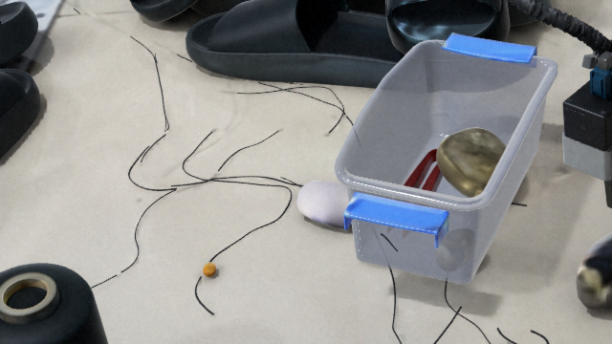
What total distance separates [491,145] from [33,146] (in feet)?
1.28

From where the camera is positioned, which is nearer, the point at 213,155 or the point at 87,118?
the point at 213,155

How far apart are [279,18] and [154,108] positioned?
0.14 meters

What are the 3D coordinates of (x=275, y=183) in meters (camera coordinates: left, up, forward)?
(0.024, -0.009, 0.909)

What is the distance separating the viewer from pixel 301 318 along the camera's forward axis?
77.9cm

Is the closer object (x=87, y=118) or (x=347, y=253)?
(x=347, y=253)

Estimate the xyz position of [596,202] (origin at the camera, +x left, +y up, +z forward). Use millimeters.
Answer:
(-214, -22, 852)

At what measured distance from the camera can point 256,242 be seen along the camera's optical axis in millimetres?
851

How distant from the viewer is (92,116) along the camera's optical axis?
102.0cm

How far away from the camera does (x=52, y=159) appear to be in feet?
3.18

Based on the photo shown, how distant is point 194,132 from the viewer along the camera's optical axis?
0.98 metres

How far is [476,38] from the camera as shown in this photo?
88.4cm

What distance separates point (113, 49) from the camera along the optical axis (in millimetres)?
1118

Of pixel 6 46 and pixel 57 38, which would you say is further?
pixel 57 38

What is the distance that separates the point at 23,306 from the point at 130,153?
12.36 inches

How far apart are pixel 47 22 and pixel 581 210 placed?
0.60m

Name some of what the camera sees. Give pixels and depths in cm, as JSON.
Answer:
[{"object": "clear plastic box", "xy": [413, 241], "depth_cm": 78.5}]

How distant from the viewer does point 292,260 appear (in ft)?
2.72
